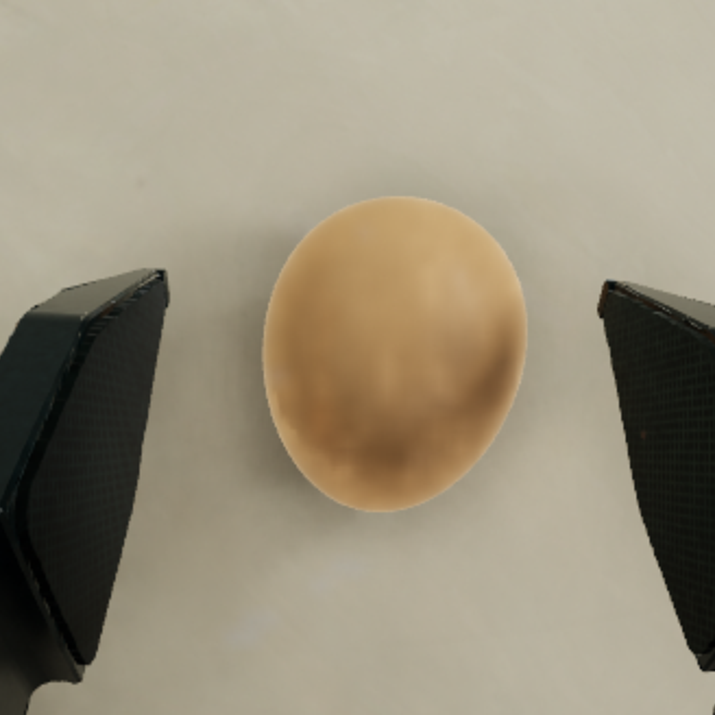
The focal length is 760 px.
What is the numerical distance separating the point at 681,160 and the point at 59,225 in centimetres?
14.2

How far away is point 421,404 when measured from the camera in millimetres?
105

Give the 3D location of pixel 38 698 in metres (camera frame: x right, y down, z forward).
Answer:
(-0.059, 0.067, 0.126)

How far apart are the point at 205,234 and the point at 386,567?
7.5cm

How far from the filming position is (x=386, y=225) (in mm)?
110

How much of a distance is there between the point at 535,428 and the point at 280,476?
1.96 inches

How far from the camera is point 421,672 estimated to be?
0.434ft

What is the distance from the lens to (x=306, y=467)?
115 mm

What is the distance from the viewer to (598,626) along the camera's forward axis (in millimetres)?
136

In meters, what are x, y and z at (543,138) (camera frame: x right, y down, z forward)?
(0.042, -0.049, 0.162)

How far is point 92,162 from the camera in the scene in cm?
15.5

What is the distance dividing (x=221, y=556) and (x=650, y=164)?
0.126 metres

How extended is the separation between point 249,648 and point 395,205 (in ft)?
0.272

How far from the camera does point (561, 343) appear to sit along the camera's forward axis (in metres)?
0.150

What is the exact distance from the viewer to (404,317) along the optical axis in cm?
10.4

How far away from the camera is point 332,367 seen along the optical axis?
0.106 metres

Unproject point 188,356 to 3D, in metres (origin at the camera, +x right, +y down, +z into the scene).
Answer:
(-0.033, 0.000, 0.145)

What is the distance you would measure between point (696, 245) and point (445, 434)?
0.288 ft
